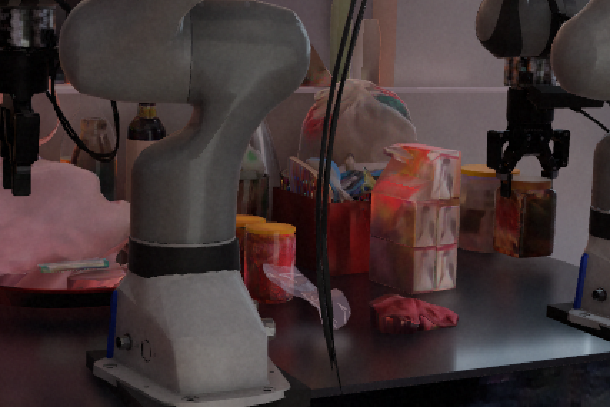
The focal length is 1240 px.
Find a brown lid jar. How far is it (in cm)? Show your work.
Pixel: (522, 229)
Edge pixels: (522, 258), (526, 189)
Span in the image = sqrt((526 - 522)**2 + (258 - 189)**2) = 69 px
Real span ~ 10.7 cm
Distance from the camera = focal length * real span / span in the image = 1240 * 10.7 / 69 = 192.3 cm
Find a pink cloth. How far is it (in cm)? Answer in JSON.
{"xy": [382, 317], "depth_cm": 150.2}
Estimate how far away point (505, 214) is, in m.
1.942
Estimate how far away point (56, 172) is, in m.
1.633
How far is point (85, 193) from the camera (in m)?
1.618
